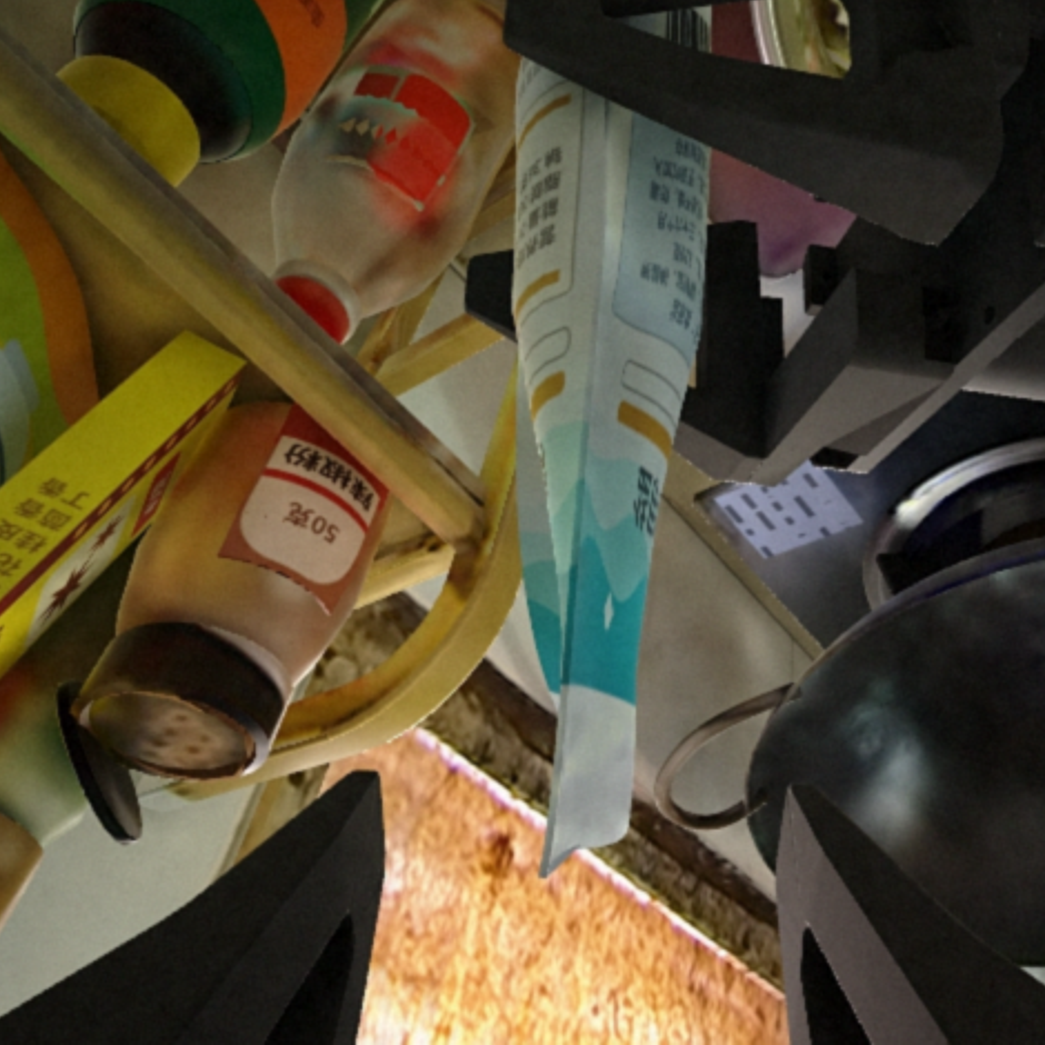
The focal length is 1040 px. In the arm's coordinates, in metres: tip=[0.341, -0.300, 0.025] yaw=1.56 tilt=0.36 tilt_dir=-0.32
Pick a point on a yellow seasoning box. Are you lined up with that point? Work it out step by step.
Yellow seasoning box: at (38, 574)
Spot straight below the gripper: (663, 340)
Offset right in the image ≈ -0.144 m
Offset up in the image ≈ -0.089 m
Image right, in the arm's axes = (cos(yaw), sin(yaw)) = (cos(1.56), sin(1.56)) = (0.011, 1.000)
Image up, in the arm's axes = (-sin(yaw), cos(yaw)) = (-1.000, 0.011)
Move = offset right × image right + offset up × image up = -0.144 × (0.011, 1.000) + (-0.089) × (-1.000, 0.011) = (0.087, -0.145) m
New position = tip + move = (0.341, -0.300) + (0.087, -0.145) = (0.428, -0.445) m
Distance to move = √(0.087² + (-0.145)²) = 0.169 m
Lined up (within 0.02 m)? 0.169 ≥ 0.02, so no
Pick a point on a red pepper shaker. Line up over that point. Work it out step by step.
Red pepper shaker: at (270, 501)
Spot straight below the gripper: (663, 340)
Offset right in the image ≈ -0.104 m
Offset up in the image ≈ -0.097 m
Image right, in the arm's axes = (cos(yaw), sin(yaw)) = (cos(1.56), sin(1.56)) = (0.011, 1.000)
Image up, in the arm's axes = (-sin(yaw), cos(yaw)) = (-1.000, 0.011)
Move = offset right × image right + offset up × image up = -0.104 × (0.011, 1.000) + (-0.097) × (-1.000, 0.011) = (0.096, -0.105) m
New position = tip + move = (0.341, -0.300) + (0.096, -0.105) = (0.437, -0.405) m
Distance to move = √(0.096² + (-0.105)²) = 0.142 m
Lined up already (within 0.02 m)? 0.142 ≥ 0.02, so no
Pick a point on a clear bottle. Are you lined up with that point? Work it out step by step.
Clear bottle: at (428, 103)
Spot straight below the gripper: (663, 340)
Offset right in the image ≈ -0.119 m
Offset up in the image ≈ -0.089 m, ignoring height (the point only appears above the landing spot because of the viewpoint)
Image right, in the arm's axes = (cos(yaw), sin(yaw)) = (cos(1.56), sin(1.56)) = (0.011, 1.000)
Image up, in the arm's axes = (-sin(yaw), cos(yaw)) = (-1.000, 0.011)
Move = offset right × image right + offset up × image up = -0.119 × (0.011, 1.000) + (-0.089) × (-1.000, 0.011) = (0.088, -0.120) m
New position = tip + move = (0.341, -0.300) + (0.088, -0.120) = (0.429, -0.420) m
Distance to move = √(0.088² + (-0.120)²) = 0.149 m
Lined up (within 0.02 m)? 0.149 ≥ 0.02, so no
